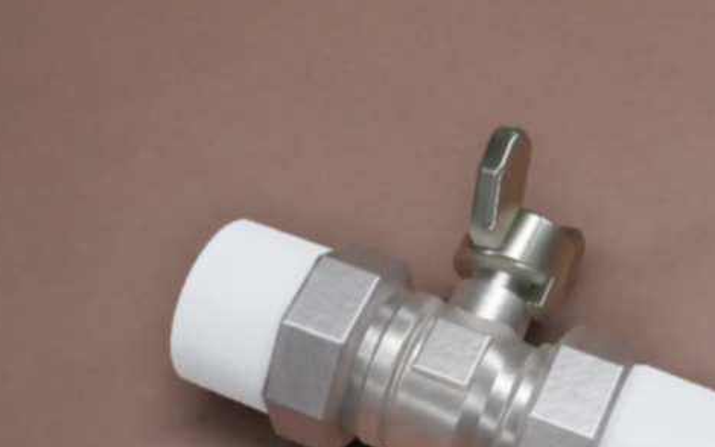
camera-to-surface at column 560, row 25 distance: 27.4 centimeters
straight-line distance the pipe fitting at column 618, row 443 to the surface at column 560, row 25: 12.2 centimeters
the pipe fitting at column 618, row 443 depth from viewpoint: 18.1 centimeters
camera-nearest of the surface at column 75, row 408 and the surface at column 72, row 53: the surface at column 75, row 408
Euclidean the surface at column 75, row 408–the surface at column 72, row 53: 8.8 centimeters
sensor-to-surface at column 17, row 35 distance: 28.5 centimeters
lens-to-surface at column 165, row 304 distance: 24.1 centimeters
